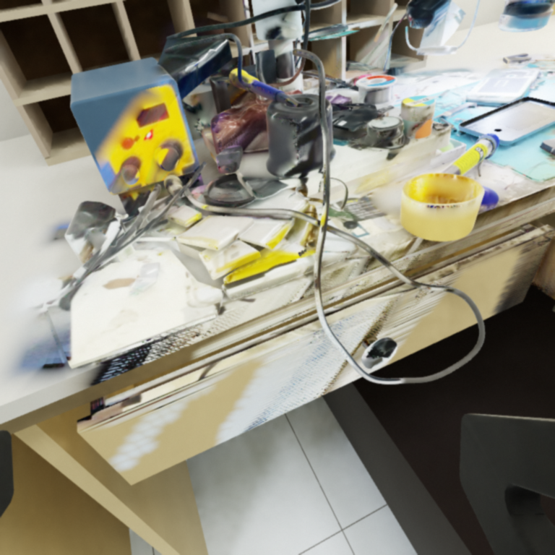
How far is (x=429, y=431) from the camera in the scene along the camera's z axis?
2.261 feet

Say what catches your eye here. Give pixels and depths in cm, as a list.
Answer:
- dark tape roll [227, 188]: 41.7 cm
- yellow tub [436, 195]: 39.2 cm
- white flat sheet [115, 320]: 31.9 cm
- soldering iron [274, 95]: 39.0 cm

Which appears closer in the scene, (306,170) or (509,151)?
(306,170)

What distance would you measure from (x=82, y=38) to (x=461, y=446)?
821 millimetres

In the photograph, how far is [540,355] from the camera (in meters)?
0.778

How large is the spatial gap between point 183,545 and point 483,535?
48.6 cm

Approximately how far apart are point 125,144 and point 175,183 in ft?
0.211

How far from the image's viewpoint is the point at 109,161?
0.407 metres

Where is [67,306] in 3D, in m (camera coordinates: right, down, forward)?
(-0.191, 0.027, 0.340)

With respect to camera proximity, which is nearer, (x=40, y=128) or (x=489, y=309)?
(x=489, y=309)

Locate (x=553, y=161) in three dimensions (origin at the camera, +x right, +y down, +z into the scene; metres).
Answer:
(0.322, -0.136, 0.438)

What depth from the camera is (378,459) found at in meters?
0.802

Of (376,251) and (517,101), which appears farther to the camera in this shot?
(517,101)

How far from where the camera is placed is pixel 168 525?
1.990 ft

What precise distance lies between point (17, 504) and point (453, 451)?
0.685 meters

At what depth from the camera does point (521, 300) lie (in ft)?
1.605

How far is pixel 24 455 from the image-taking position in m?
0.580

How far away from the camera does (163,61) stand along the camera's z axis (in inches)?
18.07
